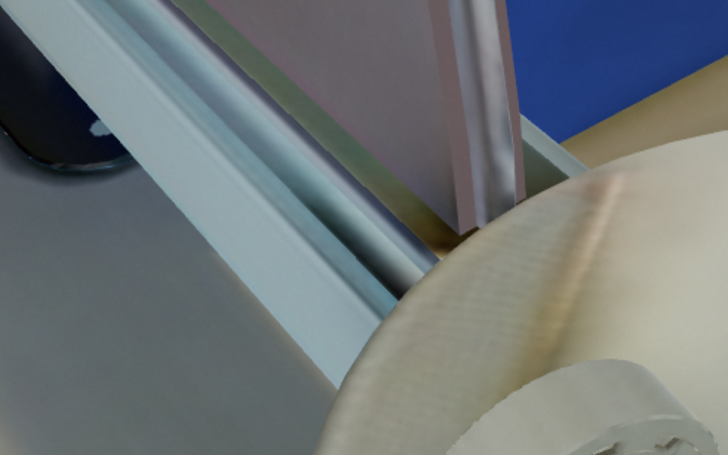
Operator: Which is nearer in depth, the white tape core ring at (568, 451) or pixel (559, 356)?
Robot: The white tape core ring at (568, 451)
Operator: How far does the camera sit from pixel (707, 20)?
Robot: 54.7 cm
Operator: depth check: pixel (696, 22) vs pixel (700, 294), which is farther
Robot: Pixel (696, 22)
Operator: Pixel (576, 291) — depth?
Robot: 26.9 cm
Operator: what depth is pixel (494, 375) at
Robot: 25.6 cm
